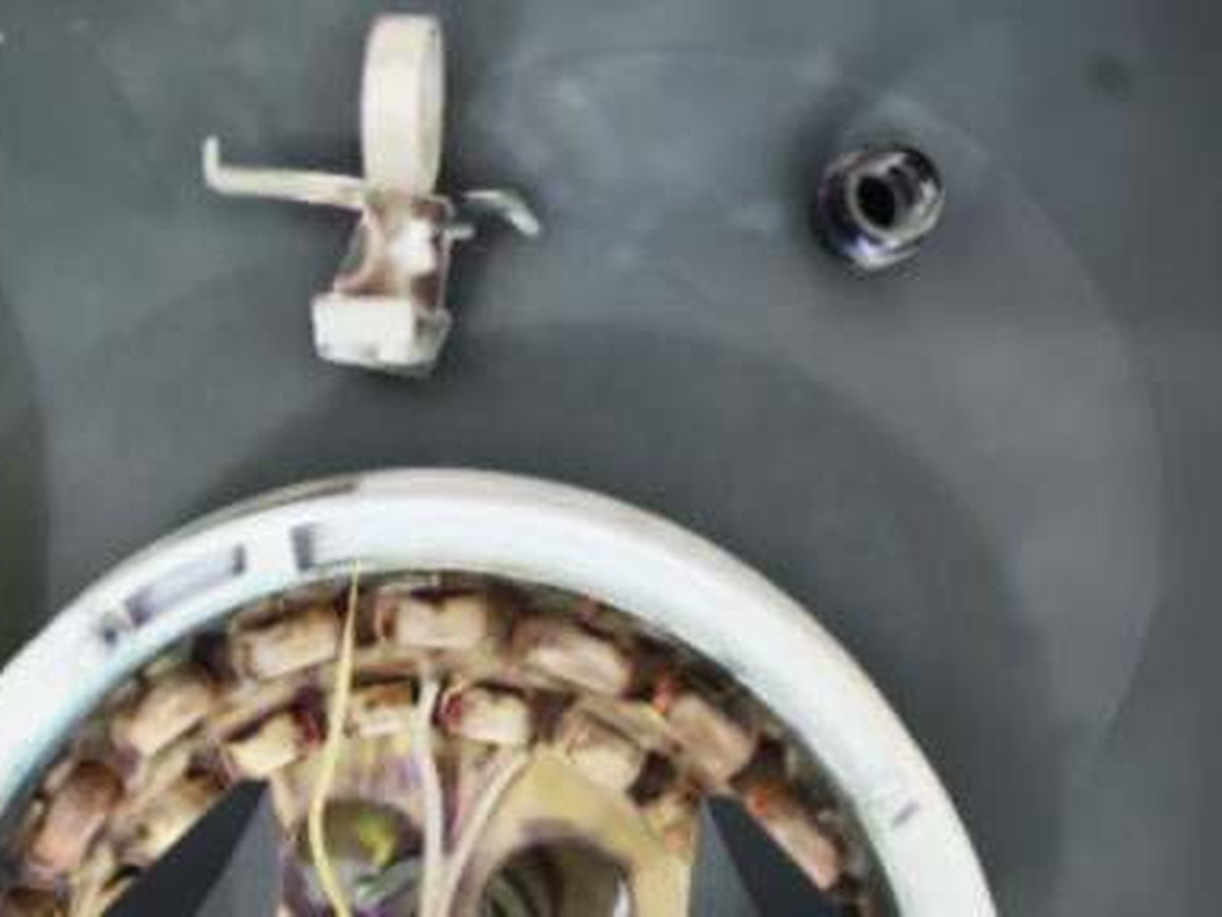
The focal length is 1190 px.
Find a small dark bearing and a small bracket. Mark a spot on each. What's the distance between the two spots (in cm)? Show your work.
Small dark bearing: at (914, 170), depth: about 23.1 cm
Small bracket: at (358, 326), depth: about 22.6 cm
Gap in the image plane: about 11.2 cm
Depth gap = 23.1 - 22.6 = 0.5 cm
Total distance = sqrt(gap in the image plane^2 + depth gap^2) = sqrt(11.2^2 + 0.5^2) = 11.2 cm
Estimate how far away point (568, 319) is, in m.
0.250
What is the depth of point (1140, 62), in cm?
24.5
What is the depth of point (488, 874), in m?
0.215
